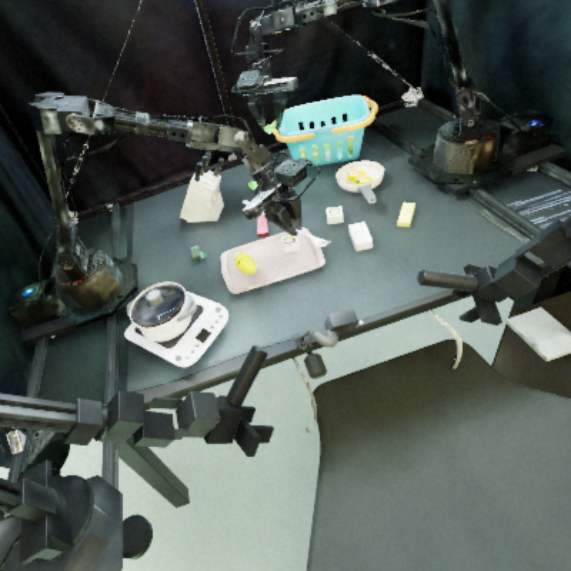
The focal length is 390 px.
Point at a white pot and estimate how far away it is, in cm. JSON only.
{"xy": [169, 333], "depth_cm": 73.6}
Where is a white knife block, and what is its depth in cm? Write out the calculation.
Pixel: (196, 200)
Opposite edges: (199, 221), (212, 173)
Size in the image = √((212 - 199)² + (221 - 173)²) = 50 px
True size ≈ 13.4 cm
Depth = focal length × true size / size in the image = 390 × 13.4 / 50 = 104.5 cm
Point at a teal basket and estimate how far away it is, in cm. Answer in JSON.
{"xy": [303, 113], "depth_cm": 117.0}
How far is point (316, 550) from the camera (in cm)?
66.9
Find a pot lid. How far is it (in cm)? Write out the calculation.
Pixel: (157, 304)
Opposite edges: (139, 325), (178, 286)
Size in the image = √((178 - 139)² + (325 - 286)²) = 55 px
True size ≈ 10.7 cm
Depth = focal length × true size / size in the image = 390 × 10.7 / 55 = 75.9 cm
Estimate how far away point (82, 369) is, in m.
0.804
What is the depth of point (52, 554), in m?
0.445
